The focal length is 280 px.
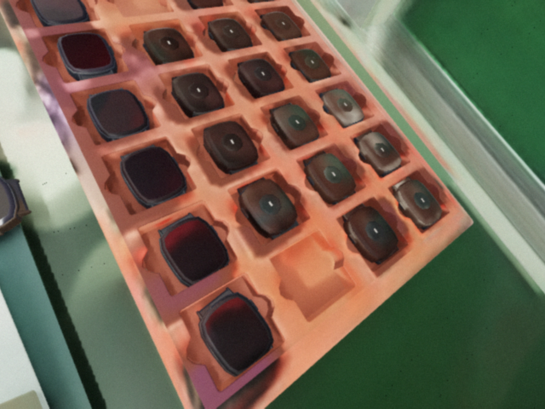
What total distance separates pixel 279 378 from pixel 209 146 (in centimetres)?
18.8

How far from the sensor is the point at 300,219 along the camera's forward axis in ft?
0.857

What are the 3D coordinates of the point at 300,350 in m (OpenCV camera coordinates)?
(0.020, 0.102, 0.197)

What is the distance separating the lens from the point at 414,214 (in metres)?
0.287

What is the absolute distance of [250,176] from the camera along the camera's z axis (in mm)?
245

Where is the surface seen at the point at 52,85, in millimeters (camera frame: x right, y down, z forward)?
(-180, -97, 227)

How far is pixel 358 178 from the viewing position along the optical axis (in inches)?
11.19

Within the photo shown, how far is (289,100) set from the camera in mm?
303

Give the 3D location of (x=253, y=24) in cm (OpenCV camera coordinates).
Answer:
(-2.2, -21.1, 32.9)

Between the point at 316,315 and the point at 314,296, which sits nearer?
the point at 316,315

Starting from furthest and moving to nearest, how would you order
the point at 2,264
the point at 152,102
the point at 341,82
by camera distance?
the point at 341,82, the point at 152,102, the point at 2,264

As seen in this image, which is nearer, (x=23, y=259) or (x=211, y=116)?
(x=23, y=259)

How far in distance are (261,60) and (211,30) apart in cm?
6.6

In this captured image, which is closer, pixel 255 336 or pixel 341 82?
pixel 255 336

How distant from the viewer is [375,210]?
27.3 cm

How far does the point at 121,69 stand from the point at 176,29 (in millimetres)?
82

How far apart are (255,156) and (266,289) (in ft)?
0.390

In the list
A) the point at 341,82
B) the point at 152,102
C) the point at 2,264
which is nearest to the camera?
the point at 2,264

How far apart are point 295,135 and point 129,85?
0.161 metres

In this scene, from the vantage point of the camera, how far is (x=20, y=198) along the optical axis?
19.2cm

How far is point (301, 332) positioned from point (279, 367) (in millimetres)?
27

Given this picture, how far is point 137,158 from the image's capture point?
223 millimetres

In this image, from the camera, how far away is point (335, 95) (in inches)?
12.76
